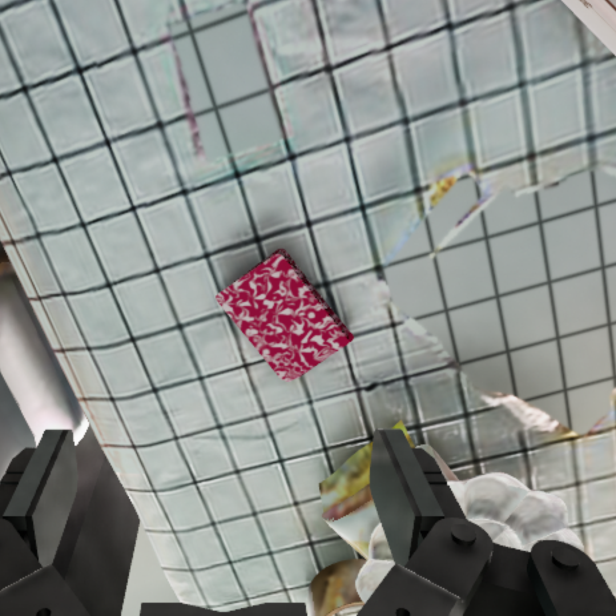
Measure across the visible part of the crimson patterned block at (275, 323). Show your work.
Actual size ~ 6.0 cm
Endpoints: (251, 343), (315, 293)
Apparent size = sqrt((315 - 251)**2 + (343 - 293)**2) = 81 px
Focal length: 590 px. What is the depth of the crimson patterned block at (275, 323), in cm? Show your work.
Distance from the camera = focal length * actual size / apparent size = 590 * 6.0 / 81 = 43.7 cm
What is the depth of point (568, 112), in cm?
38.9
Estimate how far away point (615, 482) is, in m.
0.50
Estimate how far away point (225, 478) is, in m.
0.51
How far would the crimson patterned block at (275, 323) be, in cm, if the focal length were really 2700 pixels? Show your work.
Distance from the camera = focal length * actual size / apparent size = 2700 * 6.0 / 81 = 200.0 cm
